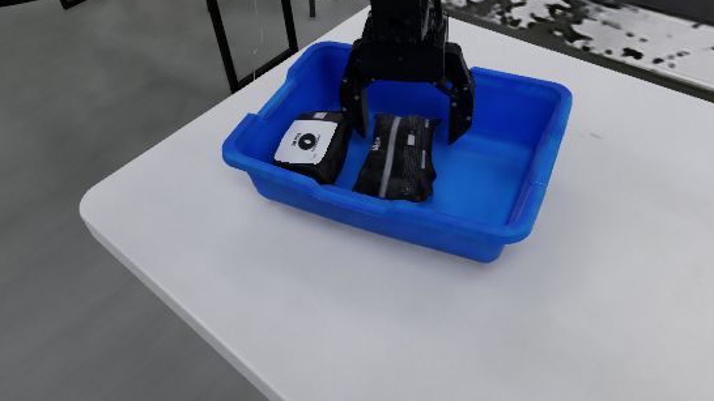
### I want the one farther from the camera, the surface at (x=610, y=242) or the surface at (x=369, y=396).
It's the surface at (x=610, y=242).

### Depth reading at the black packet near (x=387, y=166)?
Roughly 62.9 cm.

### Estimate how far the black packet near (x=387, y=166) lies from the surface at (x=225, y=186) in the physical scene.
~19.0 cm

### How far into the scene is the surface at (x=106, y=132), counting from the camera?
Around 196.6 cm.

